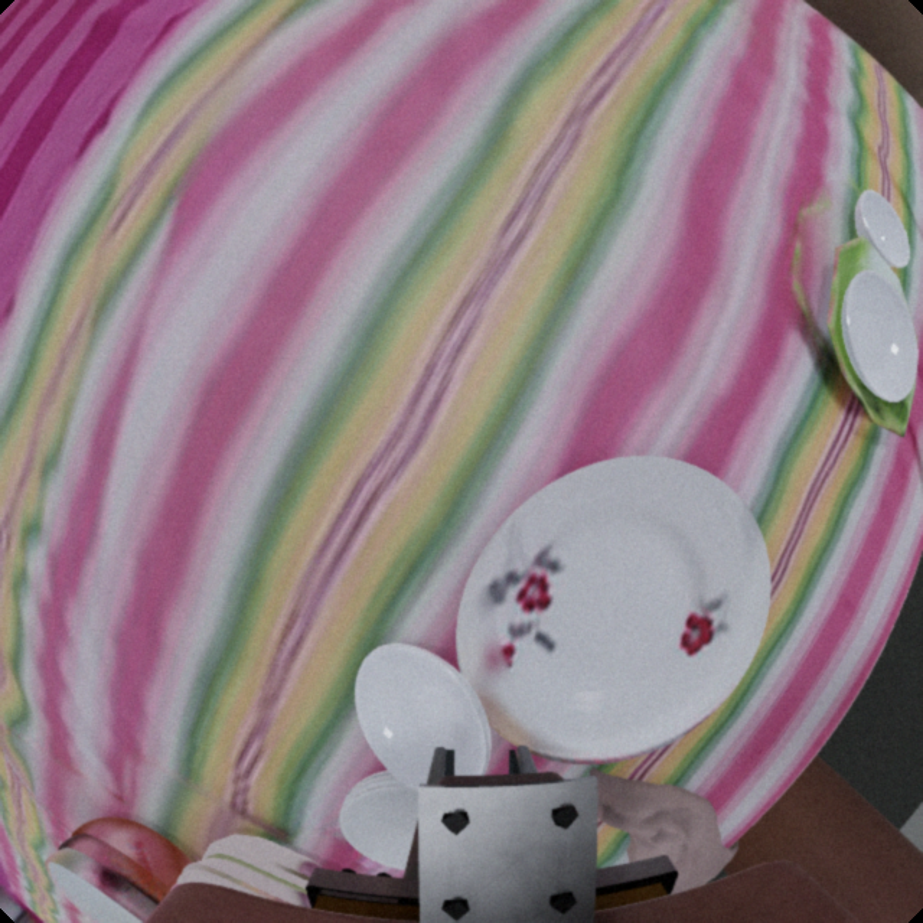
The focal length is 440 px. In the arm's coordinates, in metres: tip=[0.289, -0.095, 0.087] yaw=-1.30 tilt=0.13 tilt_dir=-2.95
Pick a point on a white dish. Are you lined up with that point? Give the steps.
White dish: at (883, 318)
Going straight down, the gripper lands at: (479, 724)
Offset right in the image ≈ 0.256 m
Offset up in the image ≈ 0.200 m
Image right, in the arm's axes = (cos(yaw), sin(yaw)) = (cos(-1.30), sin(-1.30)) = (0.267, -0.964)
Image up, in the arm's axes = (-sin(yaw), cos(yaw)) = (0.964, 0.267)
Move = offset right × image right + offset up × image up = 0.256 × (0.267, -0.964) + 0.200 × (0.964, 0.267) = (0.261, -0.193) m
Goal = tip + move = (0.289, -0.095) + (0.261, -0.193) = (0.550, -0.288) m
Distance to move = √(0.261² + (-0.193)²) = 0.325 m
Lined up (within 0.02 m)? 0.325 ≥ 0.02, so no
